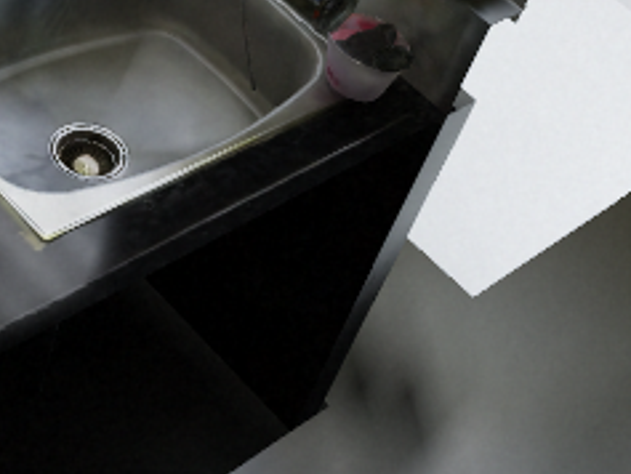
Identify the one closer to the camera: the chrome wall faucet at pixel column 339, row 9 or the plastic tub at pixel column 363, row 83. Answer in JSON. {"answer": "chrome wall faucet"}
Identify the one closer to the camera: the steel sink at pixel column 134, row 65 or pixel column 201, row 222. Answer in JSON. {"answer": "pixel column 201, row 222"}
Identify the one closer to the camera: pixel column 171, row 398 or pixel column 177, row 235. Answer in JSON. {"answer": "pixel column 177, row 235"}
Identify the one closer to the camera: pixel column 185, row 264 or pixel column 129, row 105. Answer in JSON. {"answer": "pixel column 129, row 105"}
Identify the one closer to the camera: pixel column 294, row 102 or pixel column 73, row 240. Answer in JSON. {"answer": "pixel column 73, row 240"}
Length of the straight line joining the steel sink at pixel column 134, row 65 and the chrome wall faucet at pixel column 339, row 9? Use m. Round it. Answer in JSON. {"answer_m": 0.6}
